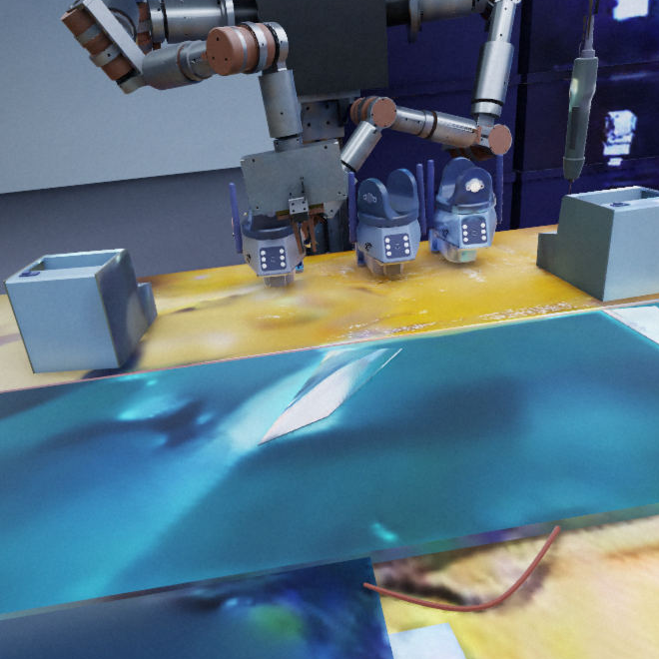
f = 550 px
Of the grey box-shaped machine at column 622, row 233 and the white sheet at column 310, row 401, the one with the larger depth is the grey box-shaped machine.
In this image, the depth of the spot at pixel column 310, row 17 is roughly 119.1 cm.
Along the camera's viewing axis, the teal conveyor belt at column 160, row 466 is 56.4 cm out.
